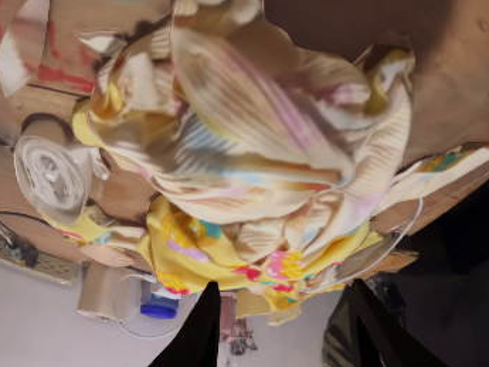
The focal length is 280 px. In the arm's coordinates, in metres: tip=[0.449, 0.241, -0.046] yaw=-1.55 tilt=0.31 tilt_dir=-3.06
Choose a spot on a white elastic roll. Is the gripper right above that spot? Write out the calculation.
White elastic roll: at (46, 156)
Going straight down, the gripper lands at: (280, 188)
Gap right in the image ≈ -0.166 m
Gap up in the image ≈ -0.006 m (as if seen from straight overhead; perspective puts the point's pixel above the landing spot)
Image right, in the arm's axes = (cos(yaw), sin(yaw)) = (cos(-1.55), sin(-1.55)) = (0.021, -1.000)
Image up, in the arm's axes = (-sin(yaw), cos(yaw)) = (1.000, 0.021)
Move = gap right × image right + gap up × image up = -0.166 × (0.021, -1.000) + (-0.006) × (1.000, 0.021) = (-0.009, 0.166) m
Target = tip + move = (0.449, 0.241) + (-0.009, 0.166) = (0.440, 0.407) m
Distance to move = √((-0.009)² + 0.166²) = 0.166 m
Lined up (within 0.02 m)? 0.166 ≥ 0.02, so no
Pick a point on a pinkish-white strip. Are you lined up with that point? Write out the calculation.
Pinkish-white strip: at (21, 63)
Going straight down, the gripper lands at: (280, 188)
Gap right in the image ≈ -0.150 m
Gap up in the image ≈ 0.065 m
Image right, in the arm's axes = (cos(yaw), sin(yaw)) = (cos(-1.55), sin(-1.55)) = (0.021, -1.000)
Image up, in the arm's axes = (-sin(yaw), cos(yaw)) = (1.000, 0.021)
Move = gap right × image right + gap up × image up = -0.150 × (0.021, -1.000) + 0.065 × (1.000, 0.021) = (0.062, 0.151) m
Target = tip + move = (0.449, 0.241) + (0.062, 0.151) = (0.511, 0.392) m
Distance to move = √(0.062² + 0.151²) = 0.163 m
Lined up (within 0.02 m)? 0.163 ≥ 0.02, so no
